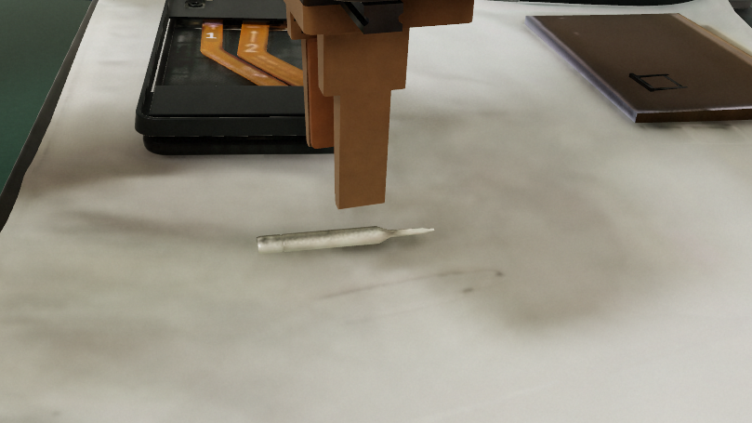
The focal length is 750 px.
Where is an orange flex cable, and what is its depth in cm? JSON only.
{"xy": [291, 75], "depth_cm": 33.2}
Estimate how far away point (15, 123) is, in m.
0.477
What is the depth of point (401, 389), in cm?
19.0
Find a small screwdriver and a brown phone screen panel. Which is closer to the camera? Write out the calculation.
Small screwdriver: at (369, 238), depth: about 23.9 cm
Brown phone screen panel: at (593, 41), depth: about 41.8 cm
Depths: 23.9 < 41.8
Answer: small screwdriver
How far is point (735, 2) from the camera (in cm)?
52.3
